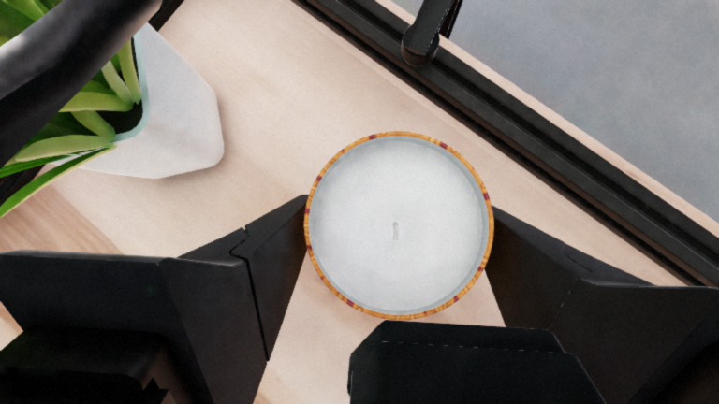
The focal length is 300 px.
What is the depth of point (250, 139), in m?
0.183
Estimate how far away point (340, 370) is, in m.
0.167
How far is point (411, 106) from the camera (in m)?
0.179
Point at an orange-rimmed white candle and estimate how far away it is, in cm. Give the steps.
Position in the image: (381, 199)
Endpoints: (304, 225), (494, 225)
Apparent size = 494 - 304 = 190 px
True size ≈ 5.8 cm
Depth = focal length * true size / apparent size = 300 * 5.8 / 190 = 9.2 cm
